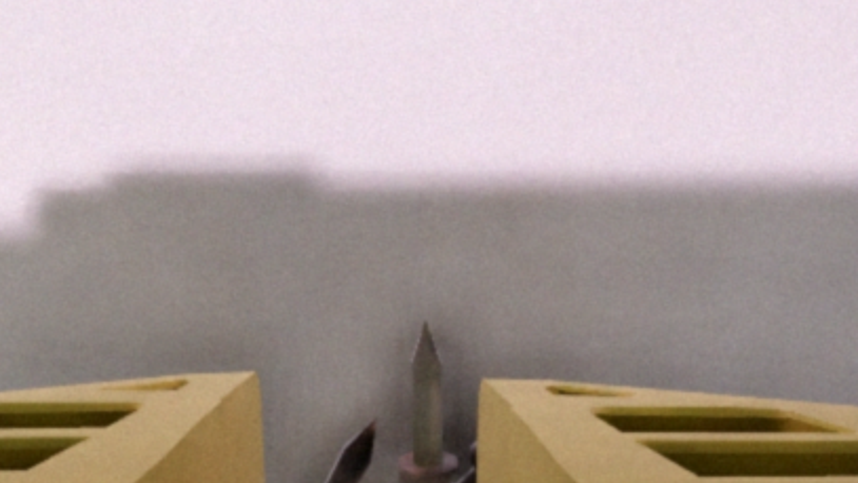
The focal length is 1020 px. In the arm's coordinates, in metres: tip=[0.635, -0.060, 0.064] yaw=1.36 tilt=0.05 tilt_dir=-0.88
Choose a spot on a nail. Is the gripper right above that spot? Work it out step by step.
Nail: pixel (422, 467)
Where the gripper would land: (375, 367)
Gap right in the picture ≈ 0.005 m
Gap up in the picture ≈ -0.007 m
Picture right, in the arm's axes = (cos(yaw), sin(yaw)) = (cos(1.36), sin(1.36)) = (0.209, 0.978)
Picture up, in the arm's axes = (-sin(yaw), cos(yaw)) = (-0.978, 0.209)
Move = gap right × picture right + gap up × picture up = 0.005 × (0.209, 0.978) + (-0.007) × (-0.978, 0.209) = (0.008, 0.003) m
Goal = tip + move = (0.635, -0.060) + (0.008, 0.003) = (0.643, -0.057) m
Length of the move = √(0.008² + 0.003²) = 0.009 m
Lined up (within 0.02 m)? 0.009 < 0.02, so yes
